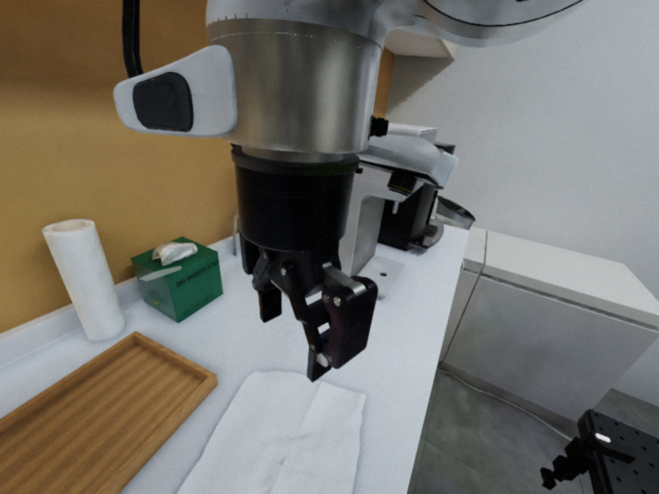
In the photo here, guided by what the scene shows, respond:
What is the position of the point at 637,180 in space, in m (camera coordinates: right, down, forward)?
(1.345, -0.291, 1.144)

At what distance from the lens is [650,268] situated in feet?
4.023

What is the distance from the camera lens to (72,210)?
0.448 metres

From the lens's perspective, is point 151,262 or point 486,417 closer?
point 151,262

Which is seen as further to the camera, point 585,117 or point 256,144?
point 585,117

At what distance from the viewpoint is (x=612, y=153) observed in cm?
115.1

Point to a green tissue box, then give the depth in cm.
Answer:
(190, 290), 53.3 cm

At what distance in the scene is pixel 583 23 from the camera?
1.059m

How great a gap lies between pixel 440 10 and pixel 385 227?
0.811 m

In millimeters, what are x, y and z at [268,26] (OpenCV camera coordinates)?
(-23, -84, 99)

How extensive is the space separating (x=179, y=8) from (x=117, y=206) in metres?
0.393

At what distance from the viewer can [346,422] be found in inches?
14.99

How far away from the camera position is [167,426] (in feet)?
1.127

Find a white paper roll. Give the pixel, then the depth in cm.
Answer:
(103, 302), 45.3 cm

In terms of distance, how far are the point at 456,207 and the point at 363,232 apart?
922mm

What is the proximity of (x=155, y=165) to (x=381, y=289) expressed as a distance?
572 millimetres

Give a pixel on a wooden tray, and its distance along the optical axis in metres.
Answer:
[178, 416], 0.357 metres

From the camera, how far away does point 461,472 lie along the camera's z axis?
106.8 cm

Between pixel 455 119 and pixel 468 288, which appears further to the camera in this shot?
pixel 455 119

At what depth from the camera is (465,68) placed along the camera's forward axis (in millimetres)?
1293
